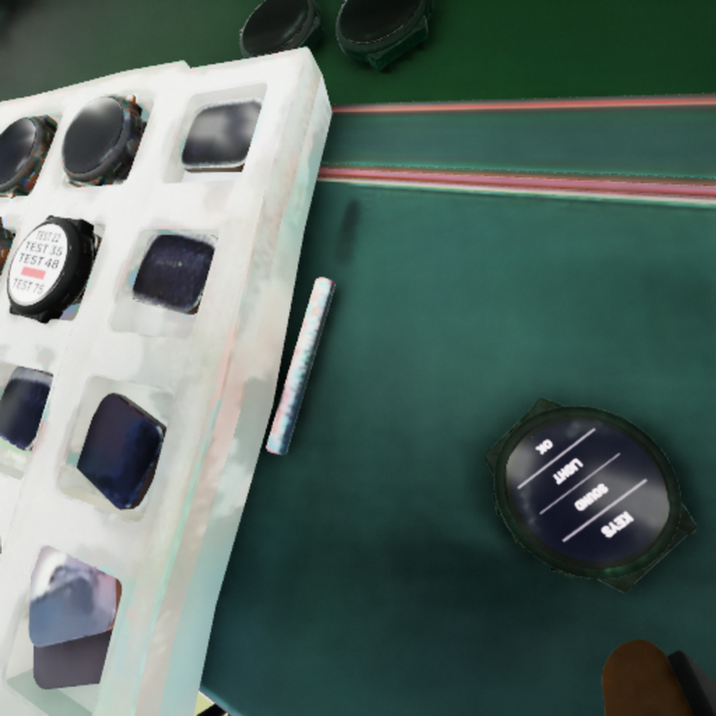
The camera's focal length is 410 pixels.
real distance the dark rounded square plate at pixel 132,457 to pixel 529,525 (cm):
15.8
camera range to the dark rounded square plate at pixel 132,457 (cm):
17.5
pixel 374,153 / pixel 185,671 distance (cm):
24.9
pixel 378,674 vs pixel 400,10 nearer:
pixel 378,674
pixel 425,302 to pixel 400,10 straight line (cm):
16.5
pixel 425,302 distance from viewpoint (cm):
18.0
